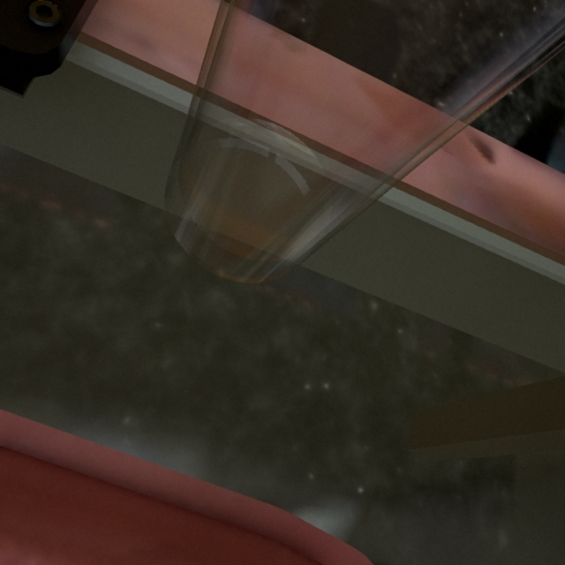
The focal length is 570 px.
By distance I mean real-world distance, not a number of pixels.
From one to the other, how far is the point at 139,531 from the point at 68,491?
0.020 m

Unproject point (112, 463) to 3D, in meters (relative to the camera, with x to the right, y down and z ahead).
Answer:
(-0.045, 0.047, 0.149)

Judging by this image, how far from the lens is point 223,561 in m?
0.134

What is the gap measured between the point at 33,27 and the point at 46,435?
0.113m

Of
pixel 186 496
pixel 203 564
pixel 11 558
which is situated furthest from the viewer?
pixel 186 496

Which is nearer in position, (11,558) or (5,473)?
(11,558)

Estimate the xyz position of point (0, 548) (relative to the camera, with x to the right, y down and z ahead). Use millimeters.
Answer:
(-53, 50, 107)

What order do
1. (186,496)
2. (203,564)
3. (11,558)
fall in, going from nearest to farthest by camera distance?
(11,558), (203,564), (186,496)

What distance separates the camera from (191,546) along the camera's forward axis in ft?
0.439

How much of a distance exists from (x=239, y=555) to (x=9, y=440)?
0.210 feet

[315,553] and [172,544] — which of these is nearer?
[172,544]

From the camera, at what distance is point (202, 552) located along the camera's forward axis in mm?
134

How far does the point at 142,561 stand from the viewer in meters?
0.120

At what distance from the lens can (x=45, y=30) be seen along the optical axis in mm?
163

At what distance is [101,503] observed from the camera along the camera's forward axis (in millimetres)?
135

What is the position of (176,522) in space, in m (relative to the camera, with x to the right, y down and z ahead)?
(-0.027, 0.060, 0.142)

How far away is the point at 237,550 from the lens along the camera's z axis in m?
0.142

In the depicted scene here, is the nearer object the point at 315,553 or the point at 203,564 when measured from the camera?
the point at 203,564

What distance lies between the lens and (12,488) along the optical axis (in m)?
0.125

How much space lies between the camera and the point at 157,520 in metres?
0.139

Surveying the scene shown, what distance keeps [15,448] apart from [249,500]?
63 millimetres

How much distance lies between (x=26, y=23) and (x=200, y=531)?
14.7 centimetres
